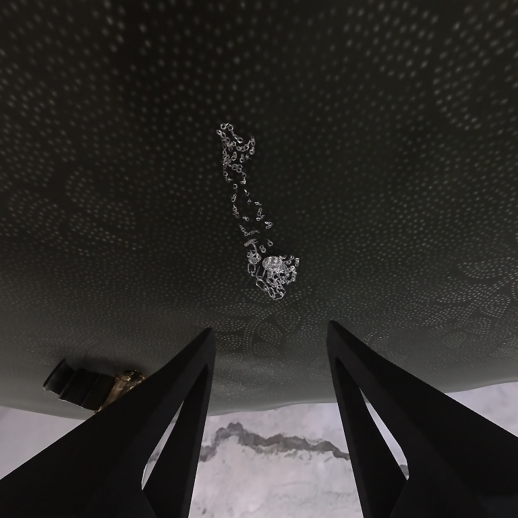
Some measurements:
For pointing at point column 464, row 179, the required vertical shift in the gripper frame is up.
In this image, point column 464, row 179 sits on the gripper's right.
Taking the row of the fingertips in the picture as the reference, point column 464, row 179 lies above it.
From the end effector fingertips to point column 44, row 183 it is 10.8cm.
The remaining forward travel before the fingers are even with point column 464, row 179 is 1.4cm.
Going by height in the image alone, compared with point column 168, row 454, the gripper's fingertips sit higher.
